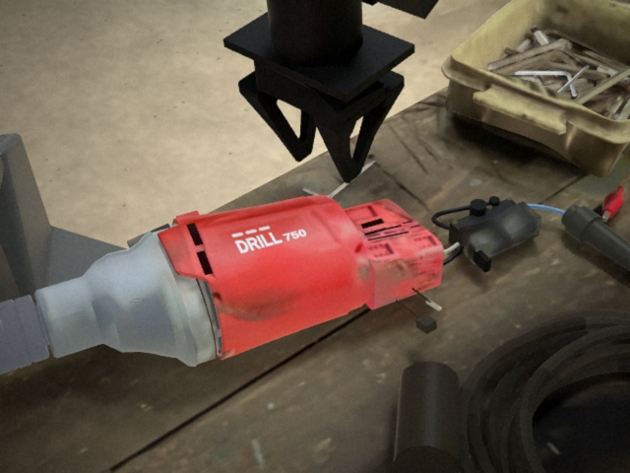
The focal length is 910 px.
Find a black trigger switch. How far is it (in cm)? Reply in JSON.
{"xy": [481, 241], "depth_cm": 57.1}
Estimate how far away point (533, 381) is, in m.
0.483
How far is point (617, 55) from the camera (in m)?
0.739
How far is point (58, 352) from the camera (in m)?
0.507
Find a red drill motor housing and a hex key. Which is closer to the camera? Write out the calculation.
Red drill motor housing: pixel (289, 243), depth ~ 51.2 cm
Hex key: pixel (529, 63), depth ~ 71.6 cm
Depths: 51.2 < 71.6
Closer: red drill motor housing
